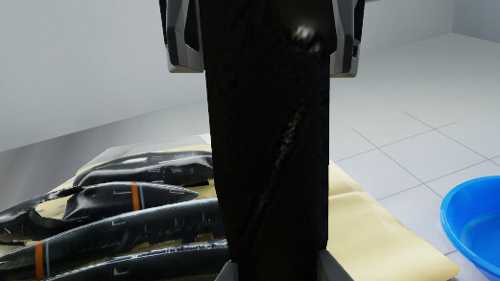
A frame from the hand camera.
- lateral correction for the long black hull near column 173, row 226: left
- the long black hull near column 173, row 226 forward separation from the jaw tips along the tool axis: 25.9 centimeters
